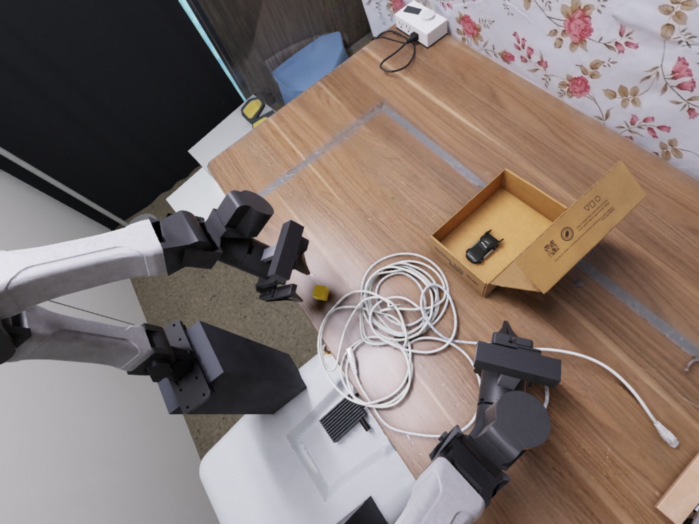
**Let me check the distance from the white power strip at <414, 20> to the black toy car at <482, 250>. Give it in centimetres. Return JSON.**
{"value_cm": 67.7}

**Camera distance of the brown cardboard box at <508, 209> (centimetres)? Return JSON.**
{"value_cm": 71.3}

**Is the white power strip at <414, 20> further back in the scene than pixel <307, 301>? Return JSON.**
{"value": true}

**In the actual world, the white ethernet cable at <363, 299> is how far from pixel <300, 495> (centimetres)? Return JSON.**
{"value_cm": 72.9}

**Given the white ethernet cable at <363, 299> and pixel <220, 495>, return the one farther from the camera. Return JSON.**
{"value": "pixel <220, 495>"}

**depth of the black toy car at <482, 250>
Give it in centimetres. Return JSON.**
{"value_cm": 68.2}

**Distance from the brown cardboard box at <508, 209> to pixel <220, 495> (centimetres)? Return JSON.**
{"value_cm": 117.1}

